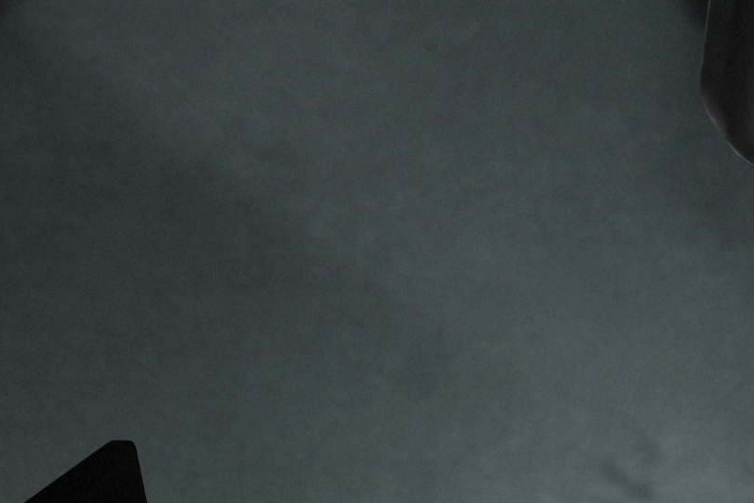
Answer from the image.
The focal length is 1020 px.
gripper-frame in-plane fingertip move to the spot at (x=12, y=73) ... 181 millimeters to the left, 59 millimeters down
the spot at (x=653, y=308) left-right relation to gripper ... right
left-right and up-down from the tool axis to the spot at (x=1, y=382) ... 219 millimeters to the left, 215 millimeters down
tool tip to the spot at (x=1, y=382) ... 426 millimeters
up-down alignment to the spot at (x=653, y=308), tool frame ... 180 millimeters down
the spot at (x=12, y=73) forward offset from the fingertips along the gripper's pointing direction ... 298 millimeters
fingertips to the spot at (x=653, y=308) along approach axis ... 307 millimeters
